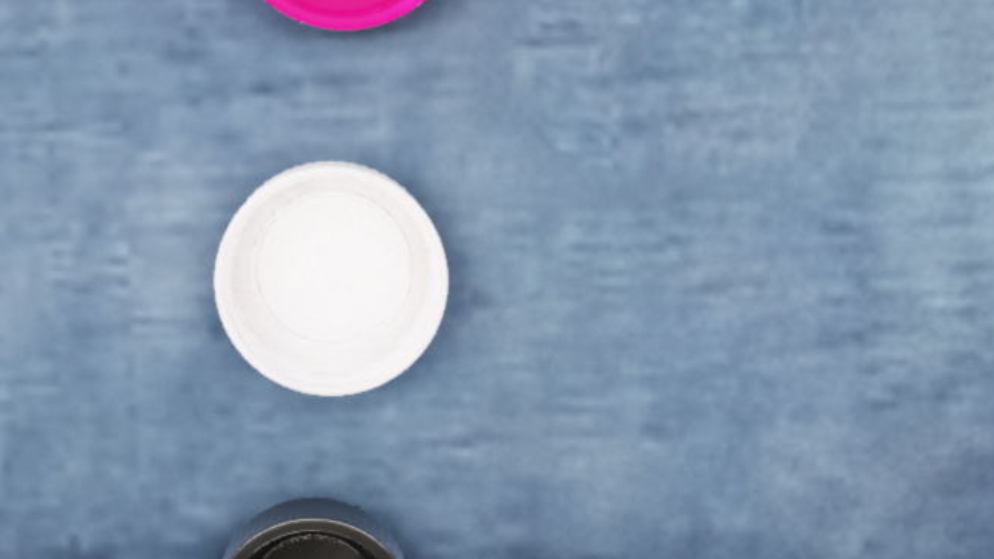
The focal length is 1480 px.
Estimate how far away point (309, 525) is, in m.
0.212
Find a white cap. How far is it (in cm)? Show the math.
Position in the image: (291, 289)
Opposite edges: (248, 197), (413, 362)
Span in the image = sqrt((413 - 248)^2 + (362 - 197)^2) = 233 px
Physical span: about 3.3 cm
Depth = focal length * physical span / span in the image = 1480 * 3.3 / 233 = 21.0 cm
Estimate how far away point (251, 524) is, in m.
0.219
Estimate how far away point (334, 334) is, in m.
0.217
